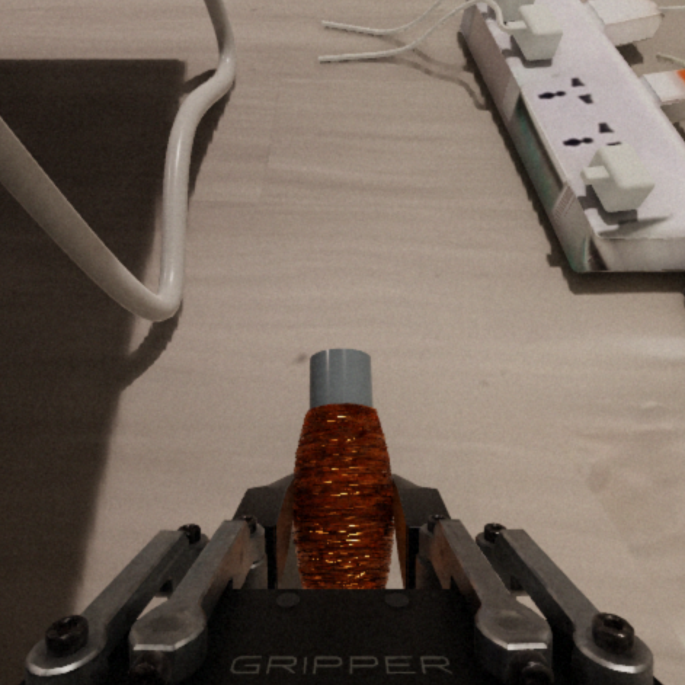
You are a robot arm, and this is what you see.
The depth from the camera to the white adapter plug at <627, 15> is 0.408 m.
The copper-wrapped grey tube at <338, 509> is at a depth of 0.154 m.
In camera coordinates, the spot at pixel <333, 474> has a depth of 0.158 m.
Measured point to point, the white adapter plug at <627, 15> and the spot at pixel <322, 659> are 0.538 m apart.
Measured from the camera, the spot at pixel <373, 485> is 0.160 m away.
